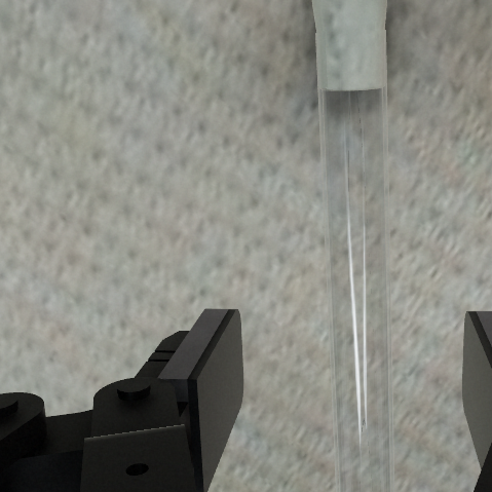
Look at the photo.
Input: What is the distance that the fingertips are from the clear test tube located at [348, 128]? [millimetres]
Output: 68 millimetres
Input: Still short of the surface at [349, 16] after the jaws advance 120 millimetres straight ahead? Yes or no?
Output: no
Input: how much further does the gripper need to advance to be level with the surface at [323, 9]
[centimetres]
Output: 5 centimetres
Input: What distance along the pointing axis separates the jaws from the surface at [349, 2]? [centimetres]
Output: 5 centimetres
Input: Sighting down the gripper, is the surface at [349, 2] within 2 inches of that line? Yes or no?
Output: no
